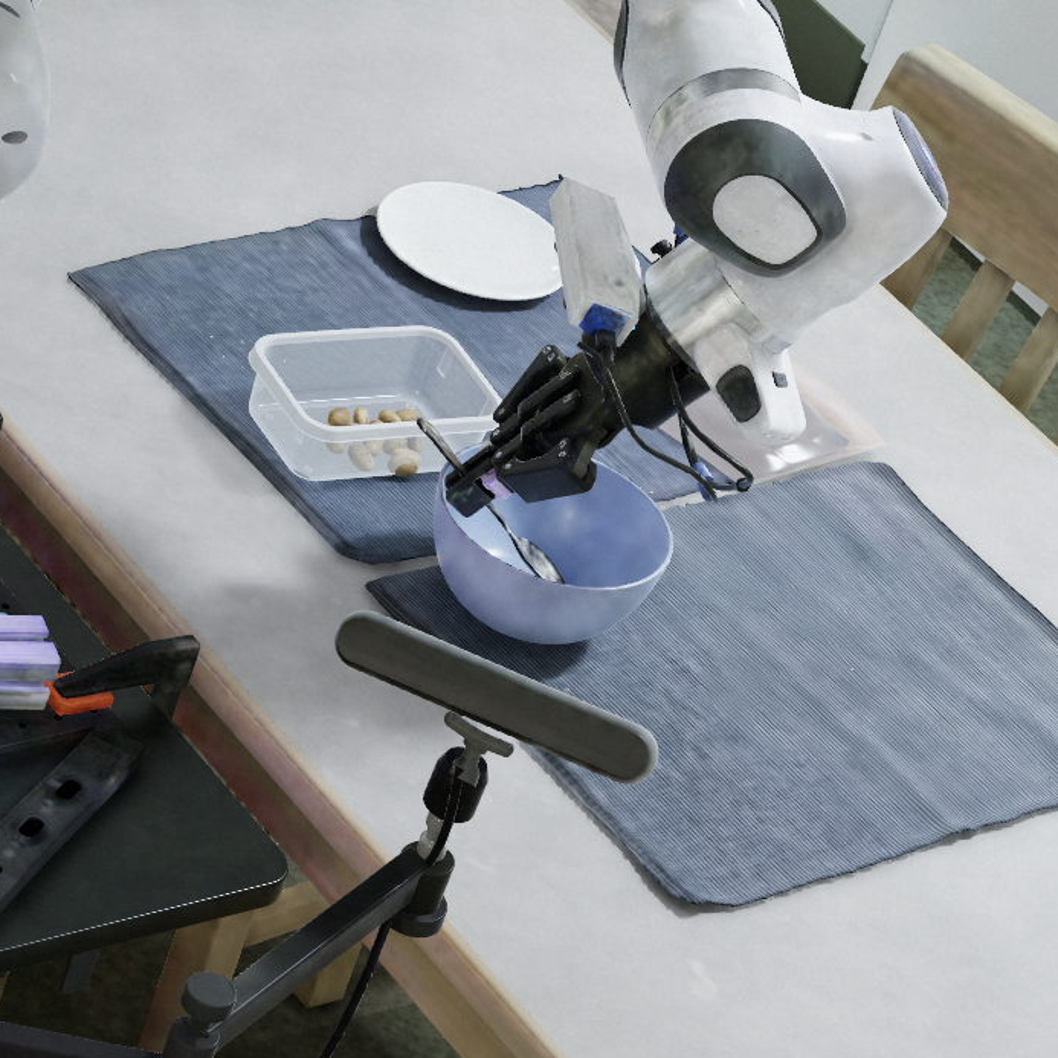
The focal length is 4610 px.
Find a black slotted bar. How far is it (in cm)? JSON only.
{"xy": [113, 753], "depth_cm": 266.8}
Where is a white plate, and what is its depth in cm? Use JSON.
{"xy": [452, 252], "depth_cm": 317.5}
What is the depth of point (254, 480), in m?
2.91
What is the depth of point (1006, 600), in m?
3.03
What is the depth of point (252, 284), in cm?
308.4
